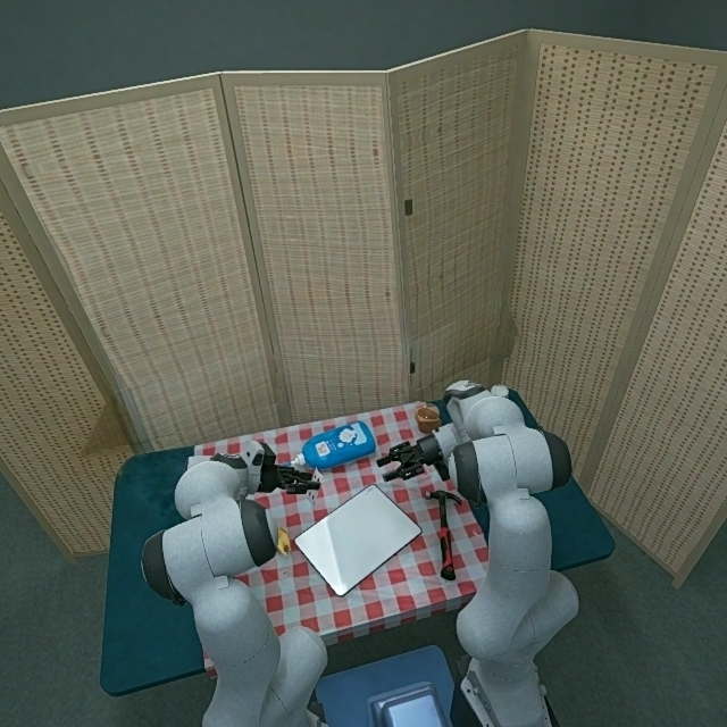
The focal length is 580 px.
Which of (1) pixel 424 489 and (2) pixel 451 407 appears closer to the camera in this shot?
(2) pixel 451 407

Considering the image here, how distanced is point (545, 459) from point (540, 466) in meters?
0.016

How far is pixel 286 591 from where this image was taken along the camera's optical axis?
155.1 cm

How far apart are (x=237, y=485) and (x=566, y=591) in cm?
66.8

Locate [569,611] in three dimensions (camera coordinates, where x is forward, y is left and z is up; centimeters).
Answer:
(112.2, -40.0, -48.2)

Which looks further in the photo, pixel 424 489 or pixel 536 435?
pixel 424 489

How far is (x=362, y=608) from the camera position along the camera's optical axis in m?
1.508

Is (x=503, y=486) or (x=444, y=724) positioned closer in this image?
(x=503, y=486)

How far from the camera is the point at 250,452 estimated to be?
4.696ft

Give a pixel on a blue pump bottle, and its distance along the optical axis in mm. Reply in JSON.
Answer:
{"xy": [352, 440], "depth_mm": 1851}

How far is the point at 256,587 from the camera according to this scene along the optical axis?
1.562m

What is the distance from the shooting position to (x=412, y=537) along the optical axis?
1.648m

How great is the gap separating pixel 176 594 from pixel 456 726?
1.140 m

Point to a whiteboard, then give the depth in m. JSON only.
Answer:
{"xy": [341, 554], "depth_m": 1.619}

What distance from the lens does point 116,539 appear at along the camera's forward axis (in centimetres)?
169.2

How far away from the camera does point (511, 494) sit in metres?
1.006

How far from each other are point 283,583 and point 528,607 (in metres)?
0.750

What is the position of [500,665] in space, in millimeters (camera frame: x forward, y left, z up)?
(1199, -284, -625)

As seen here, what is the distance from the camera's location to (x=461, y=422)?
4.652 ft
